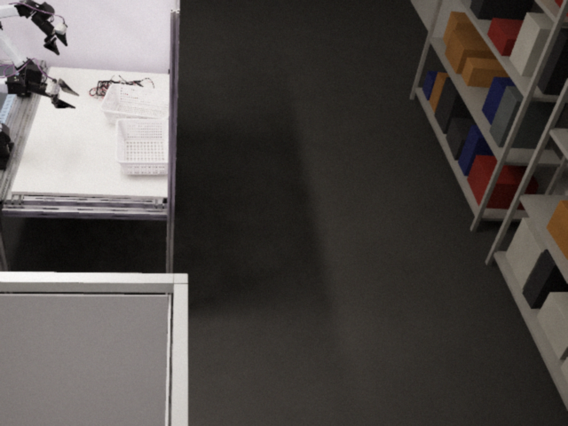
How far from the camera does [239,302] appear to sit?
368.3 cm

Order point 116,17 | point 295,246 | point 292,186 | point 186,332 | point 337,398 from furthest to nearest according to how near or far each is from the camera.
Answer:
point 292,186 → point 295,246 → point 116,17 → point 337,398 → point 186,332

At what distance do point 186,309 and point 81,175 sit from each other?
76.45 inches

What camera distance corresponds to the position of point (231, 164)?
4606 mm

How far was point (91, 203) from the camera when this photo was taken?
3.056 meters

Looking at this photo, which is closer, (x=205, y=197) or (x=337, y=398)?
(x=337, y=398)

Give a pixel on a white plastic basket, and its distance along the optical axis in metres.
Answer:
[120, 146], 3.223 metres

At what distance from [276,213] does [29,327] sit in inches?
113.24

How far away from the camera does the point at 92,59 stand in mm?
3885

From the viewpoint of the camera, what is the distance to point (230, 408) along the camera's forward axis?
317.9 centimetres

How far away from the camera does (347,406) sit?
128.78 inches

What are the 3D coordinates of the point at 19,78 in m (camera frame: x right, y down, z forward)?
(-1.144, -0.580, 2.938)

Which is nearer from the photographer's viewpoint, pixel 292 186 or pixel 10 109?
pixel 10 109

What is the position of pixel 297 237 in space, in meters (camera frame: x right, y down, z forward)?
(0.084, 0.148, 4.137)

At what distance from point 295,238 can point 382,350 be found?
919 mm

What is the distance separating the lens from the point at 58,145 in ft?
10.765

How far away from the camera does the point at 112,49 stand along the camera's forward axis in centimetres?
385.7

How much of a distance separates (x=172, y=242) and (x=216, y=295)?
24.36 inches
